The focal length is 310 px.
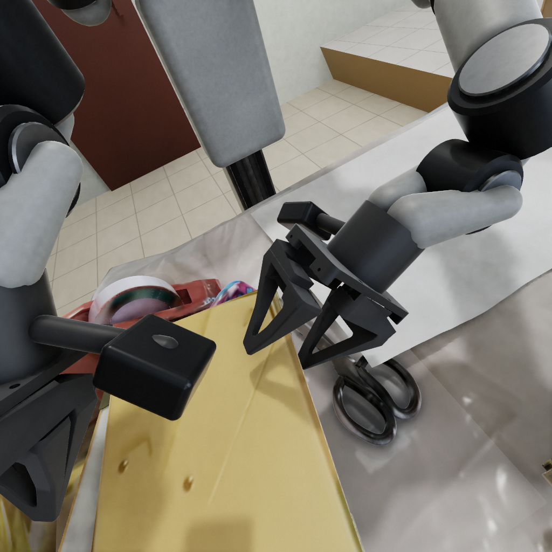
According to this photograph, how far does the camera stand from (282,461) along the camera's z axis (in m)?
0.216

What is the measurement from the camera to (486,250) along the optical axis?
39.2 centimetres

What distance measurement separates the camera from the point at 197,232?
1.942 m

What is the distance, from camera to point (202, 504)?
0.214 meters

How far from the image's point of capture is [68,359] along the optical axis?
16.5 cm

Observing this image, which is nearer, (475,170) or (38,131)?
(38,131)

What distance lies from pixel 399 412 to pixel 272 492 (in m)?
0.150

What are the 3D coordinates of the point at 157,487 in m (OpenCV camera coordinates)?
(-0.086, 0.154, 0.229)

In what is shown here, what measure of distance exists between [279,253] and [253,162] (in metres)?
0.626

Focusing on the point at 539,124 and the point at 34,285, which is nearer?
the point at 34,285

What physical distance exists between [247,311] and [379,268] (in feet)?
0.460

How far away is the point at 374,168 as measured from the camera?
0.561 metres

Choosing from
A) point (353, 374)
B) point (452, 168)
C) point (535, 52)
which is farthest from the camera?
point (353, 374)

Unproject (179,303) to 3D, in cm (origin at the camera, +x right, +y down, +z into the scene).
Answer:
(-12.7, 3.7, 41.2)

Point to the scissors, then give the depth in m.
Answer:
(385,405), 0.305 m

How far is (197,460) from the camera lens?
0.233 metres

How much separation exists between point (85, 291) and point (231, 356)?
76.11 inches

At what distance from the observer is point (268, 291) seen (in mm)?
245
